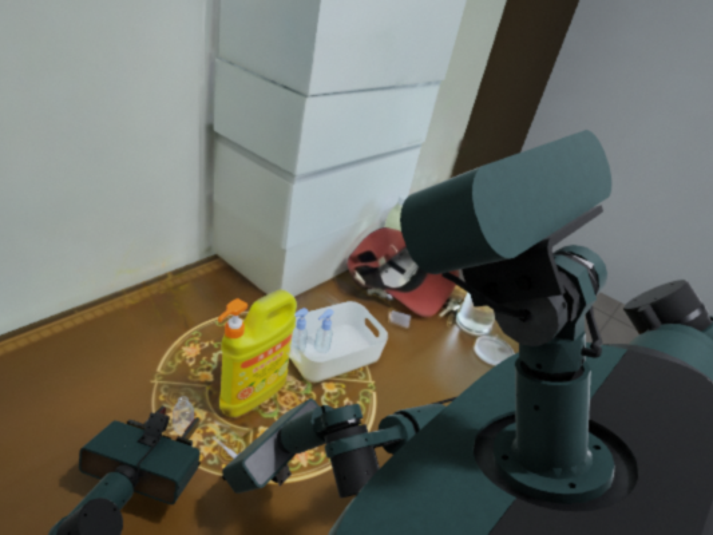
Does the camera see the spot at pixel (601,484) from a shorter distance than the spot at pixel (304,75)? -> yes
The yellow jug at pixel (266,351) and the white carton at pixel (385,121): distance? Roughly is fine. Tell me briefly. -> approx 61 centimetres
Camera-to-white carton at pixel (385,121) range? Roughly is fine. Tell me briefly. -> Its depth is about 116 centimetres.
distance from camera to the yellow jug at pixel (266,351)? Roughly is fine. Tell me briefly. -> About 85 centimetres from the camera.
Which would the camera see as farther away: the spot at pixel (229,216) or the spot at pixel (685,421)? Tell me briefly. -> the spot at pixel (229,216)
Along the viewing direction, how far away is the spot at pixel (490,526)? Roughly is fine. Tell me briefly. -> It's 26 centimetres away.
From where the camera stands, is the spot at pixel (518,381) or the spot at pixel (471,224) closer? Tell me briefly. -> Looks like the spot at pixel (471,224).
